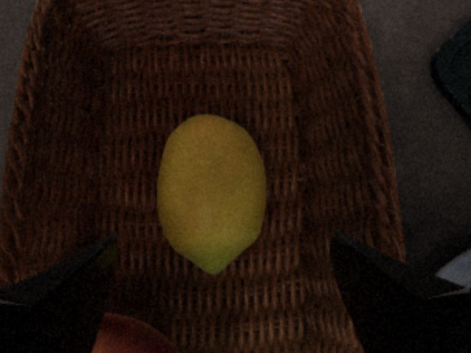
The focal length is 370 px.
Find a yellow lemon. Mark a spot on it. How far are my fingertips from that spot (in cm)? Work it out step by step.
Where the fingertips would meet: pixel (228, 250), depth: about 13.3 cm
Yellow lemon: pixel (193, 210), depth: about 15.5 cm
Forward = object depth - fingertip depth = 15.5 - 13.3 = 2.2 cm
Right of the fingertips: about -1.5 cm
Down from the fingertips: about -1.1 cm
Total distance = sqrt(forward^2 + right^2 + down^2) = sqrt(2.2^2 + (-1.5)^2 + (-1.1)^2) = 2.9 cm
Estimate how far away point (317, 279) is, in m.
0.187
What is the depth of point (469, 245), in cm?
21.5
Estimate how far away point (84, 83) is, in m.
0.219
